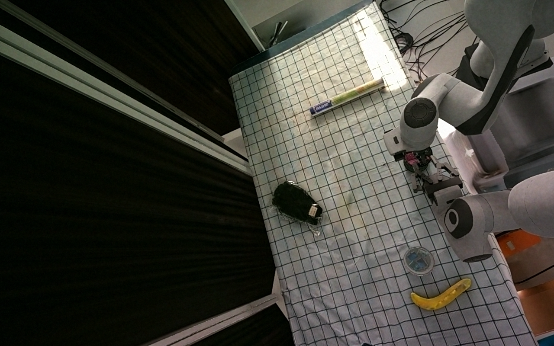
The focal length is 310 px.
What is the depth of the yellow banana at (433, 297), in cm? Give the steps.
True size ≈ 15.7 cm
Opposite edges: (415, 303), (465, 289)
Size in pixels = √((465 − 415)² + (303 − 289)²) = 52 px
Distance = focal length × true size / size in pixels = 310 × 15.7 / 52 = 93.6 cm
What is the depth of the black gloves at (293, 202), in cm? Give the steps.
True size ≈ 23.1 cm
Opposite edges: (271, 192), (322, 216)
Size in pixels = √((322 − 271)² + (216 − 192)²) = 56 px
Distance = focal length × true size / size in pixels = 310 × 23.1 / 56 = 127.9 cm
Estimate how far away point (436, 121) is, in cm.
72.0
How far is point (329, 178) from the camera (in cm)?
122.2
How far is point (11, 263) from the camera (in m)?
0.586
